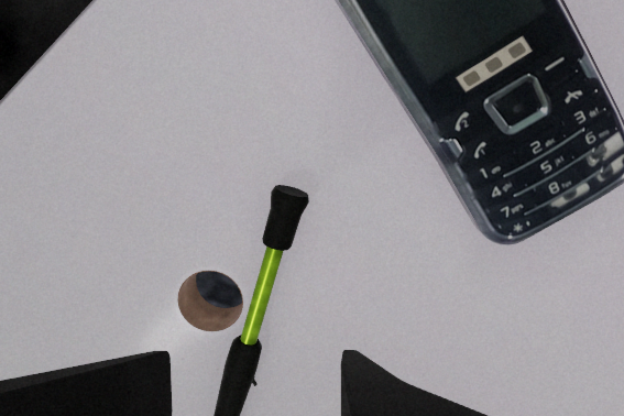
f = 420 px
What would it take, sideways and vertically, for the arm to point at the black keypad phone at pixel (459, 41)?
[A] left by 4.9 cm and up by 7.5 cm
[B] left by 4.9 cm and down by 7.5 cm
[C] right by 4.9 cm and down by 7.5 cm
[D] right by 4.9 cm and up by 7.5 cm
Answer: D
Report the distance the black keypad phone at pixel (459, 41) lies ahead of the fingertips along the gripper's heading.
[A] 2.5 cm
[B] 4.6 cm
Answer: B
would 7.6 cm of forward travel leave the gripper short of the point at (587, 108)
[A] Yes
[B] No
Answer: B
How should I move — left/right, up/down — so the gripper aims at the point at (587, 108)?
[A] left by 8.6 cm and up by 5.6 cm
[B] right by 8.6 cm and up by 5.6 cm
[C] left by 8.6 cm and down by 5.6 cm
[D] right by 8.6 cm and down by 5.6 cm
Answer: B
